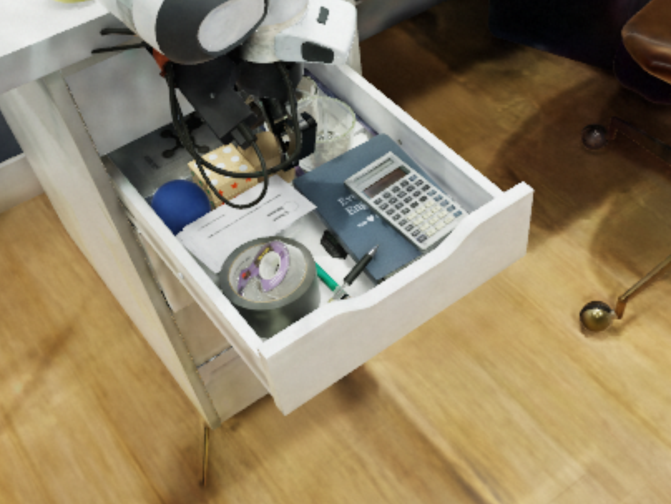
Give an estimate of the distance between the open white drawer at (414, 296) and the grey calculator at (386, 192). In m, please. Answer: 0.15
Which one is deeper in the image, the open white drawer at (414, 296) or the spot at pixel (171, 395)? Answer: spot at pixel (171, 395)
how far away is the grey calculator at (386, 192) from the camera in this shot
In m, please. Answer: 0.91
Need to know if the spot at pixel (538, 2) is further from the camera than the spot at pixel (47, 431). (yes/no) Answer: yes
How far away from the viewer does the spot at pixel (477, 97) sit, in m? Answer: 1.85
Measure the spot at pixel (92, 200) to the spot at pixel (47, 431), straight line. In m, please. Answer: 0.54
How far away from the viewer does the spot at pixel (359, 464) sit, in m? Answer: 1.27
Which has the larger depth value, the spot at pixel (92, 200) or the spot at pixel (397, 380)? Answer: spot at pixel (397, 380)
